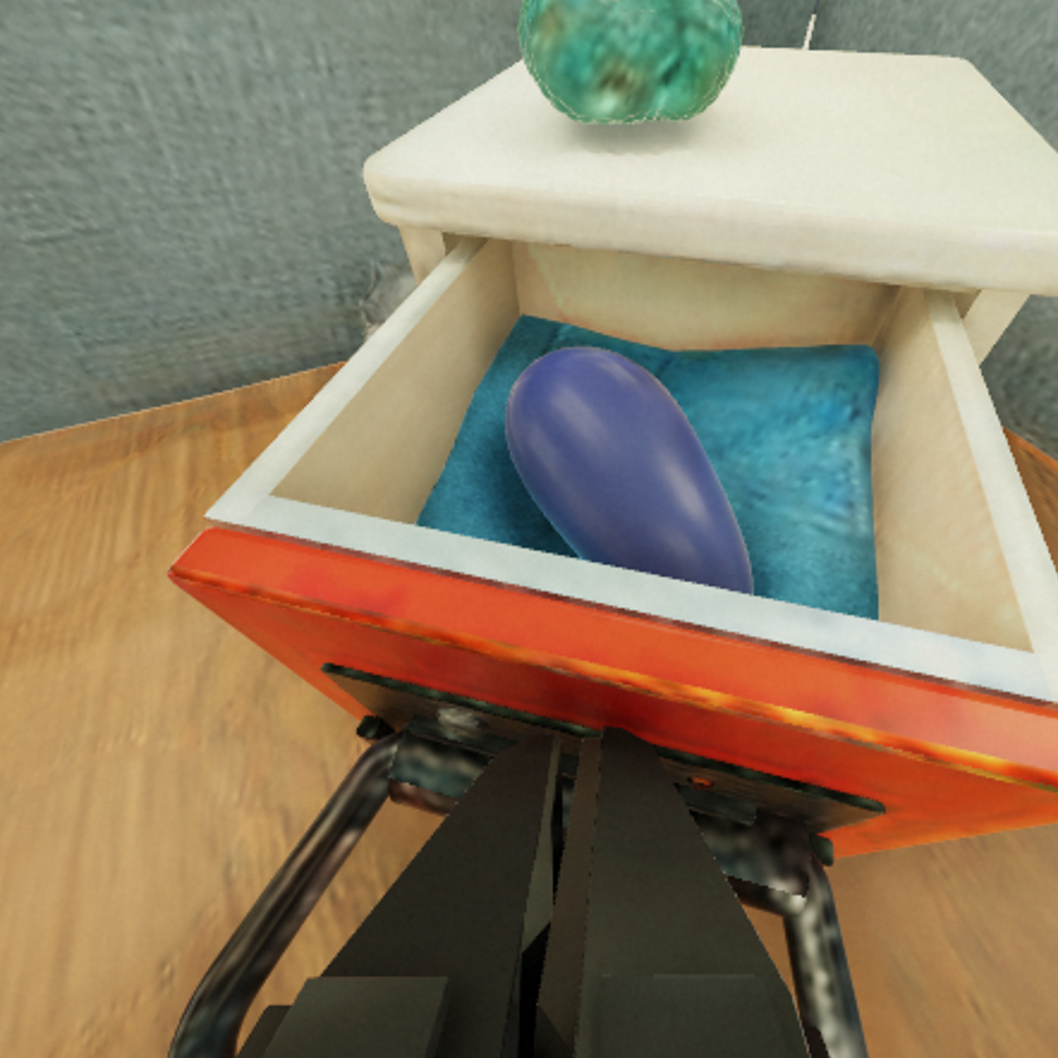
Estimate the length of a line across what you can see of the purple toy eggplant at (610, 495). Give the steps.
Physical size ~ 3.5 cm
Opposite edges: (555, 528), (700, 445)
Size in pixels = sqrt((700 - 555)**2 + (528 - 445)**2) = 167 px
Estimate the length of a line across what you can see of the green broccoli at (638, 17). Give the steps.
Physical size ~ 4.6 cm
Opposite edges: (520, 17), (741, 17)
Size in pixels = 741 - 520 = 221 px
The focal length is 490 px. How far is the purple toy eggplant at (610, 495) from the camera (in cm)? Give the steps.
Distance from the camera = focal length * physical size / size in pixels = 490 * 3.5 / 167 = 10.3 cm
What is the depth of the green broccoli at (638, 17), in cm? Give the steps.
Distance from the camera = focal length * physical size / size in pixels = 490 * 4.6 / 221 = 10.2 cm
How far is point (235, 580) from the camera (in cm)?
6.3
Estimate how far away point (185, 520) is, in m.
0.18
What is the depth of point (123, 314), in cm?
20.5
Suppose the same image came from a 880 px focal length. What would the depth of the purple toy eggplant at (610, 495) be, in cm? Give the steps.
Distance from the camera = focal length * physical size / size in pixels = 880 * 3.5 / 167 = 18.4 cm
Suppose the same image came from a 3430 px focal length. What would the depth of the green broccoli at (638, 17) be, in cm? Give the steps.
Distance from the camera = focal length * physical size / size in pixels = 3430 * 4.6 / 221 = 71.4 cm
